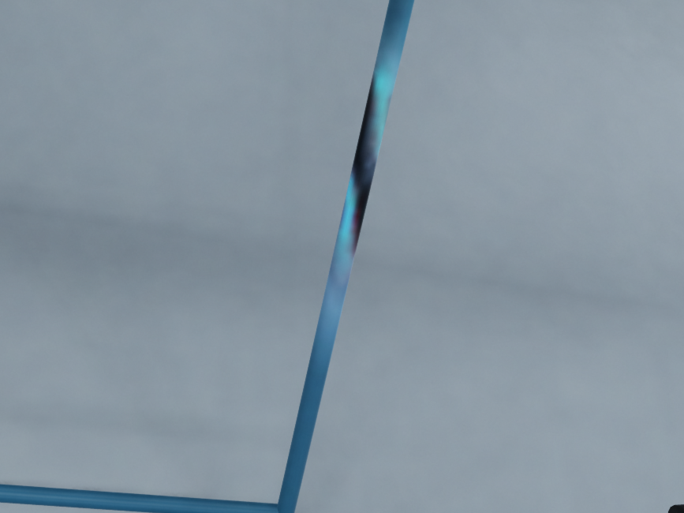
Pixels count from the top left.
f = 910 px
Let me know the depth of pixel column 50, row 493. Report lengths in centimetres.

59.8

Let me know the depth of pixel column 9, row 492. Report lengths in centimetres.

59.1

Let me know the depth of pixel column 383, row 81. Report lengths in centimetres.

49.0

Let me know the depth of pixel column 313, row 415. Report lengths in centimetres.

59.0

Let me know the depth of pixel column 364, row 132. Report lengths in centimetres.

50.4

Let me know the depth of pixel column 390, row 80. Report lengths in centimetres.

49.0

